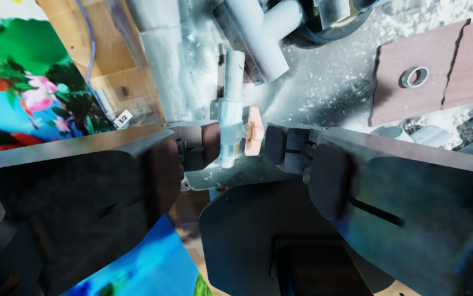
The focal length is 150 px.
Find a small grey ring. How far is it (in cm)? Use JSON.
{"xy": [407, 76], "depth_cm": 16.4}
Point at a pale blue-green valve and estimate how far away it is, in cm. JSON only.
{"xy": [231, 126], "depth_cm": 17.0}
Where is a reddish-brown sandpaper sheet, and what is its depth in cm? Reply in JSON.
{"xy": [395, 102], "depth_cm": 18.0}
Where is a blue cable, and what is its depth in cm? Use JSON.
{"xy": [88, 21], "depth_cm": 38.4}
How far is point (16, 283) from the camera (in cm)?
2.7
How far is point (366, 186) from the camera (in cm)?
4.7
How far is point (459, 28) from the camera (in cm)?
14.9
